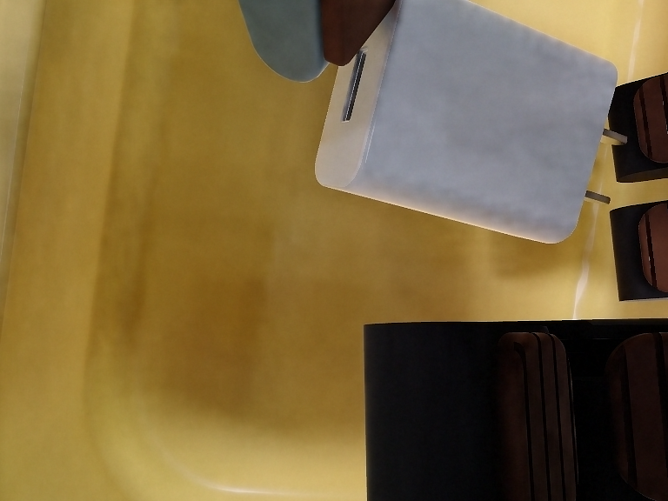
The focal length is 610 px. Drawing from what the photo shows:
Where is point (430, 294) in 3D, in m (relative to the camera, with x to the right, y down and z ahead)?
(0.026, 0.012, 0.166)

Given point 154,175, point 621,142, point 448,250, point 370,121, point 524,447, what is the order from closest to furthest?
point 524,447
point 370,121
point 621,142
point 154,175
point 448,250

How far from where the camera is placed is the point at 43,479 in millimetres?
106

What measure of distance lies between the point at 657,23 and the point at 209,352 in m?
0.154

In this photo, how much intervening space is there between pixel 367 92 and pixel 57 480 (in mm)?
90

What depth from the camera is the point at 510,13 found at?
0.552 ft

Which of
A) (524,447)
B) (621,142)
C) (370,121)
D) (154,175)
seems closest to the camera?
(524,447)

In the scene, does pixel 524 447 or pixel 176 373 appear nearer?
pixel 524 447

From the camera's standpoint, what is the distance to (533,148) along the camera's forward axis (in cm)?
10.7

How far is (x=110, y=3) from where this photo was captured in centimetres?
11.4

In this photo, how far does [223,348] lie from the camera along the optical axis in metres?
0.152

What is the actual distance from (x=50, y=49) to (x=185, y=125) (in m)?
0.061

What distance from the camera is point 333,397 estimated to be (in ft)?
0.526

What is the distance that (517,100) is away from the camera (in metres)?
0.105

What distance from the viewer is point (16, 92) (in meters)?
0.081

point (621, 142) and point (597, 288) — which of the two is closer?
point (621, 142)

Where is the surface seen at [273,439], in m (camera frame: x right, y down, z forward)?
(-0.016, 0.049, 0.157)

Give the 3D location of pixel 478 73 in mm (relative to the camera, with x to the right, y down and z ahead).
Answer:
(24, -29, 101)

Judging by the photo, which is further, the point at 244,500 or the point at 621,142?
the point at 244,500

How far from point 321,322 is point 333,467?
39 mm

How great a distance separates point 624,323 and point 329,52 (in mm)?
53

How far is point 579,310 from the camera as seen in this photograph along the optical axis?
0.585 feet
